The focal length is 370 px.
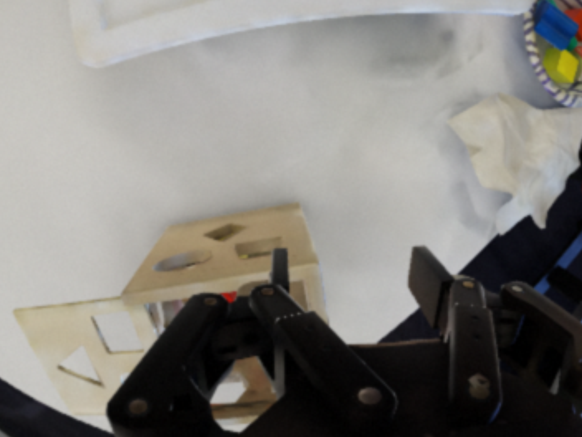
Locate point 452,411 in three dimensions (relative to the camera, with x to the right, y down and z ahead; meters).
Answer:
(0.035, 0.041, 0.066)

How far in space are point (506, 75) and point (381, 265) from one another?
0.845 feet

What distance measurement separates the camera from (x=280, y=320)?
95mm

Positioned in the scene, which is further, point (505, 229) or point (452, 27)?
point (505, 229)

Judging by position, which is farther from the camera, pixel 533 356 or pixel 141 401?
pixel 533 356

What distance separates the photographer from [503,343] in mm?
115

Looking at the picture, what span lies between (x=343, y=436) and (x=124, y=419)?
0.045m

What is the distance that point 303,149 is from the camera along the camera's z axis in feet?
1.159

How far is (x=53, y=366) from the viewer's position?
263 millimetres

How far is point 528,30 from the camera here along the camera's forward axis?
0.287 m

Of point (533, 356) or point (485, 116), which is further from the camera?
point (485, 116)

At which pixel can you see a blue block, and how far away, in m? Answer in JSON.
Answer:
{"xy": [548, 20], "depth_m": 0.271}

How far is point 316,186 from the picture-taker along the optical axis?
365 millimetres

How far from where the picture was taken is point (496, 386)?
0.066 meters

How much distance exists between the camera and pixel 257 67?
0.326 metres

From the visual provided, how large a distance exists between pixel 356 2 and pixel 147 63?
0.690 feet

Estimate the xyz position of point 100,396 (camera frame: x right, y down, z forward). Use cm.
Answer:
(-17.2, 15.9, 27.6)

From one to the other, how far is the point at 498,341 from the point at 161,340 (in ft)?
0.374
